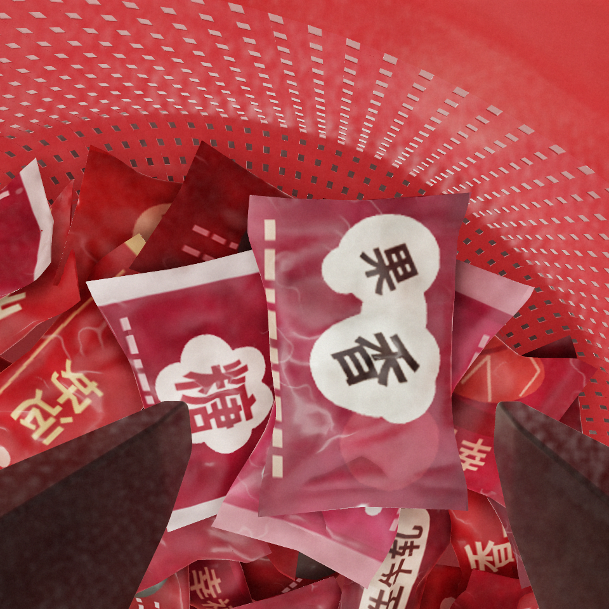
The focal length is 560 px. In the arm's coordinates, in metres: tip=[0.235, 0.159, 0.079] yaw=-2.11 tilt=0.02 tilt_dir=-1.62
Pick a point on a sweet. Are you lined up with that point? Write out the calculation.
Sweet: pixel (11, 266)
Spot straight below the gripper: (348, 362)
Gap right in the image ~ -0.086 m
Gap up in the image ~ 0.021 m
Image right, in the arm's axes = (cos(yaw), sin(yaw)) = (cos(-2.11), sin(-2.11)) = (-0.513, -0.858)
Image up, in the arm's axes = (-sin(yaw), cos(yaw)) = (0.858, -0.513)
Move = gap right * image right + gap up * image up = -0.086 * (-0.513, -0.858) + 0.021 * (0.858, -0.513) = (0.062, 0.063) m
Target = tip + move = (0.235, 0.159) + (0.062, 0.063) = (0.297, 0.222) m
Length of the move = sqrt(0.062**2 + 0.063**2) = 0.088 m
Lined up (within 0.02 m)? 0.088 >= 0.02, so no
